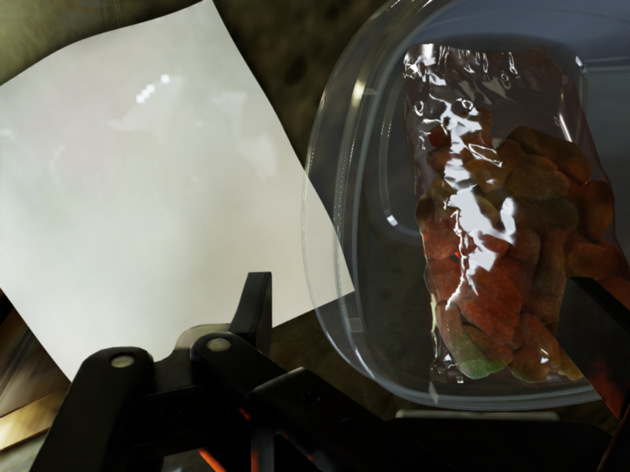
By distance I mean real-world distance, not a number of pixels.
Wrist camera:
As the crow flies, the point at (291,278) to the point at (25,463) is 0.19m.
The camera sees the point at (153,328) at a depth of 0.27m.
The point at (25,463) is at a depth of 0.30m.
The point at (294,173) sits 0.25m from the camera.
From the lens, the point at (98,6) is about 0.21m away.
From the camera's viewpoint, the closer of the point at (113,311) and the point at (533,437) is the point at (533,437).
Along the camera's viewing axis, the point at (291,278) is 0.27m out.
